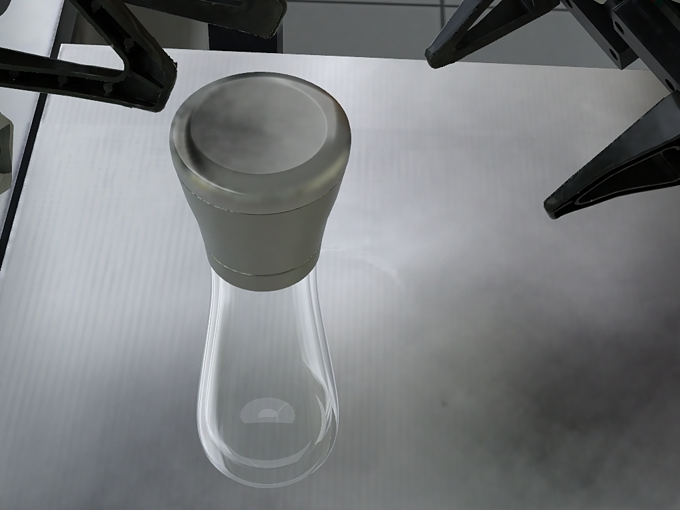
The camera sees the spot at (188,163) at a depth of 49 centimetres.
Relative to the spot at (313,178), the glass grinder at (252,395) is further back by 9 centimetres.
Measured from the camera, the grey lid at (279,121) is 50 centimetres away.
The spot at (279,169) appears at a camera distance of 49 centimetres.
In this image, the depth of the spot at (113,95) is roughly 41 centimetres.
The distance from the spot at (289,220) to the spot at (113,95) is 10 centimetres.
